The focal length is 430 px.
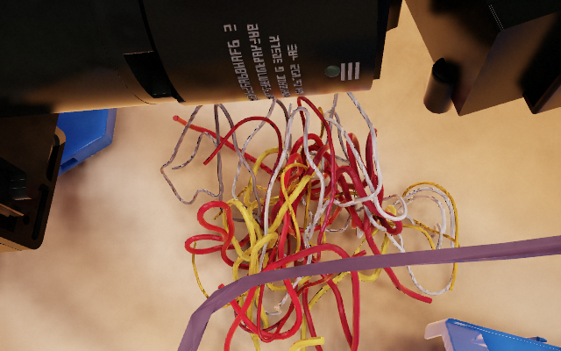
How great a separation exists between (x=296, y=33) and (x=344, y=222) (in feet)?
0.571

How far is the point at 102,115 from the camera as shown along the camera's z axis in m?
0.281

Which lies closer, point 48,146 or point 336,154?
point 48,146

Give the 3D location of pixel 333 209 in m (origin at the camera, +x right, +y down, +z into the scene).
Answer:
(0.031, 0.020, 0.255)

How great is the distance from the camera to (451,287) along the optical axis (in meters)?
0.205

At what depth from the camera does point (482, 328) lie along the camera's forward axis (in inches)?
6.66

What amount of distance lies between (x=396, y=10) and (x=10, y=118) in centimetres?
11.5

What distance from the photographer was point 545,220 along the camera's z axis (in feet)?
0.790

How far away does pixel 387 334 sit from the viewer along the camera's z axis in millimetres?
226

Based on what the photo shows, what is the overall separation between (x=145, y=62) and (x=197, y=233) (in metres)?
0.162

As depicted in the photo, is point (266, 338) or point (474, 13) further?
point (266, 338)

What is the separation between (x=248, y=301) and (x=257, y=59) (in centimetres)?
13.1

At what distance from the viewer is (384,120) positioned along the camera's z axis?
0.274 meters

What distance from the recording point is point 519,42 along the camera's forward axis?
85 mm

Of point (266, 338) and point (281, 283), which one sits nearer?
point (266, 338)

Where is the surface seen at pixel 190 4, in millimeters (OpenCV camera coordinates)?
(-18, -35, 88)

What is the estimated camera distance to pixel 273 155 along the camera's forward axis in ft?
0.892
